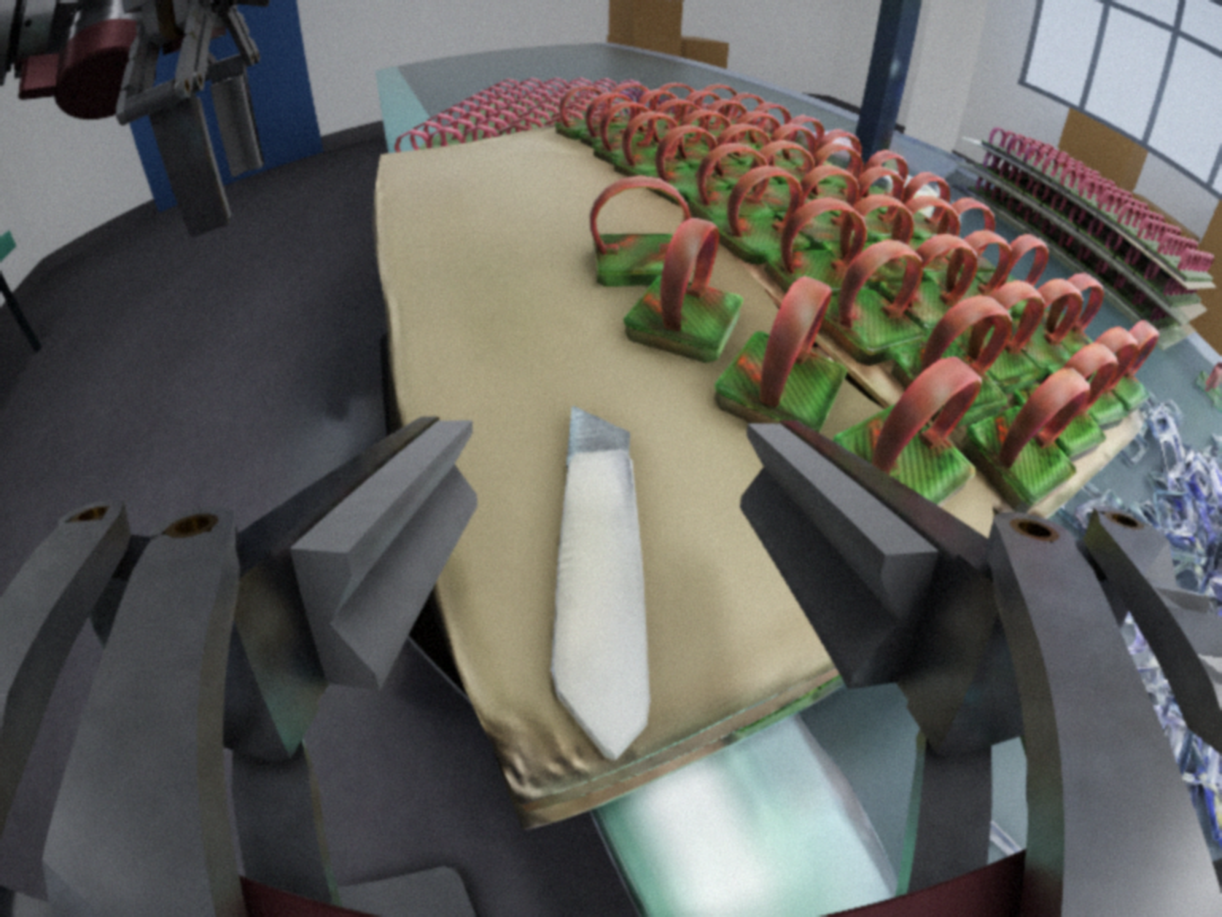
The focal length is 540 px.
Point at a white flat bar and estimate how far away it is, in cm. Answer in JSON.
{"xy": [597, 628], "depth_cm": 13.1}
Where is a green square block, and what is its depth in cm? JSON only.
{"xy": [1023, 454], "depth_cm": 17.1}
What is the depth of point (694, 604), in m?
0.144
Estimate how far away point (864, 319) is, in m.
0.225
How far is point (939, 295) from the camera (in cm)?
24.9
